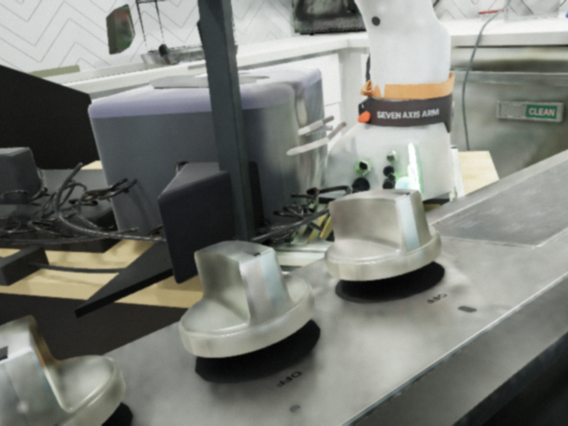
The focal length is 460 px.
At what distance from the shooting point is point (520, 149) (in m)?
1.319

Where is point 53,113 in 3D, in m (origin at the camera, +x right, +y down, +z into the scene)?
(-0.563, -0.244, 1.134)

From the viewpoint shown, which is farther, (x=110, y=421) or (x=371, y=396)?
(x=110, y=421)

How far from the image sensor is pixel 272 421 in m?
0.134

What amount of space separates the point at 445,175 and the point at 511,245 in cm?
48.3

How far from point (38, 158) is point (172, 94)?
66.7 cm

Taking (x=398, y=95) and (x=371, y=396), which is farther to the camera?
(x=398, y=95)

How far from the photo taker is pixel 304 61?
1.707 m

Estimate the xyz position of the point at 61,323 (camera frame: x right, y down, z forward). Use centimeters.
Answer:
(-37.9, 18.8, 79.0)

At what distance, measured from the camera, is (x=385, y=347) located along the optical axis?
15.8 cm

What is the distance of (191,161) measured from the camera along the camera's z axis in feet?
1.947

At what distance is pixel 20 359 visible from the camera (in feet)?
0.403

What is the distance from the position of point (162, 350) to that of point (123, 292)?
32.7 cm

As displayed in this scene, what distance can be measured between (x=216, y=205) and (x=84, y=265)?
267 millimetres

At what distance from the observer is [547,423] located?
126 mm

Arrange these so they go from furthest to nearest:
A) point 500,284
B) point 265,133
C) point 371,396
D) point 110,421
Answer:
point 265,133, point 500,284, point 110,421, point 371,396

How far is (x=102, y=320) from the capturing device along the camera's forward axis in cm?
75.9
